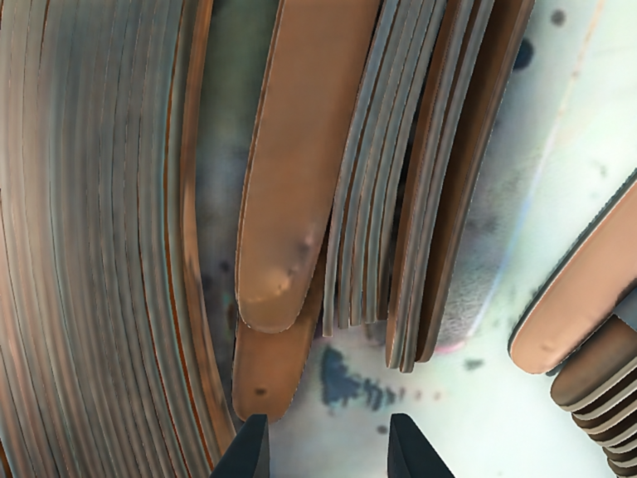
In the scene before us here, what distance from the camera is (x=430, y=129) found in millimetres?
143

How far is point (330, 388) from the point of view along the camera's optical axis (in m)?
0.184

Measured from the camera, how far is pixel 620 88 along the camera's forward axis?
162mm

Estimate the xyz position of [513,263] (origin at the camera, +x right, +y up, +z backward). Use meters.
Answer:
(0.055, -0.007, -0.174)

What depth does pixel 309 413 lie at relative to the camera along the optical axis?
0.186 meters

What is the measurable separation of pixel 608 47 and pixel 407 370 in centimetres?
9.9

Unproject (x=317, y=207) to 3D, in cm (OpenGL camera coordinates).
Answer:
(0.0, 0.8, -15.6)

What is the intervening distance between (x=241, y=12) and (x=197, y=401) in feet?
0.330

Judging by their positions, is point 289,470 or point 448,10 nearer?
point 448,10

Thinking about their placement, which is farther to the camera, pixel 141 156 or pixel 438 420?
pixel 438 420

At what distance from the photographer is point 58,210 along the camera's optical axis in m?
0.147

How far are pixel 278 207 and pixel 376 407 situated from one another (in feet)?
0.234

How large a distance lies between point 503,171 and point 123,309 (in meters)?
0.106

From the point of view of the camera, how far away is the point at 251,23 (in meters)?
0.157

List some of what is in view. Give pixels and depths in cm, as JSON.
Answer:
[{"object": "stack strip", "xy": [184, 108], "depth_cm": 14.2}]

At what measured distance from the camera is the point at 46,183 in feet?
0.476

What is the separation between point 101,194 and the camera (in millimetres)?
146

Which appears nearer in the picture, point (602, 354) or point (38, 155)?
point (38, 155)
